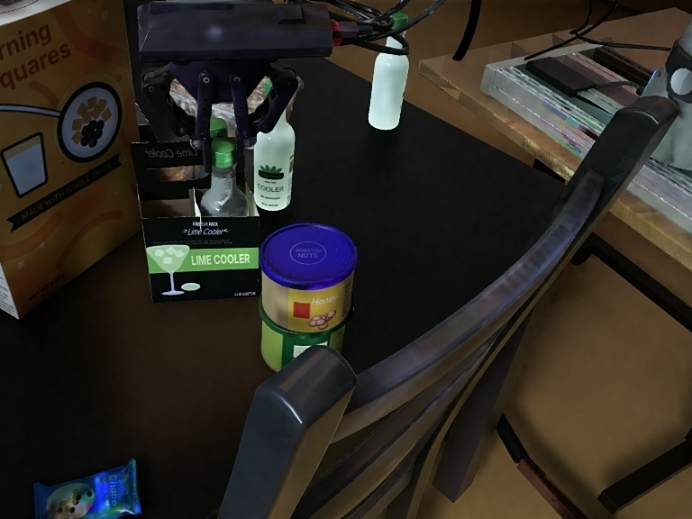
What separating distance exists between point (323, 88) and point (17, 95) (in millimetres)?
599

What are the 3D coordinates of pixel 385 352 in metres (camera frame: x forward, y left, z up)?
(0.698, -0.040, -0.095)

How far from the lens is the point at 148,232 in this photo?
65.2cm

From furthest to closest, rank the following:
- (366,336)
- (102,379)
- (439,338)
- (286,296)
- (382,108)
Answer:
(382,108) → (366,336) → (102,379) → (286,296) → (439,338)

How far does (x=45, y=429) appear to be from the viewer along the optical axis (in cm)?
59.1

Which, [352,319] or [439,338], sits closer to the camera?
[439,338]

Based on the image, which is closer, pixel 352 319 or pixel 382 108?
pixel 352 319

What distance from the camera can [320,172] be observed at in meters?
0.926

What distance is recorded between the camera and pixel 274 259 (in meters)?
0.600

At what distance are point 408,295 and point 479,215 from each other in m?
0.188

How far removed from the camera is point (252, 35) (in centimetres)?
46.5

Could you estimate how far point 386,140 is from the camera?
1004 mm

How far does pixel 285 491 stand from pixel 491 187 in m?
0.668

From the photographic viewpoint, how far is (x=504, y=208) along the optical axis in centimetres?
90.5

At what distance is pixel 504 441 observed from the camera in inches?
55.32

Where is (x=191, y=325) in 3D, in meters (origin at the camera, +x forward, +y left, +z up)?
(0.698, 0.160, -0.069)

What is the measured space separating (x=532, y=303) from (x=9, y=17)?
1.761ft
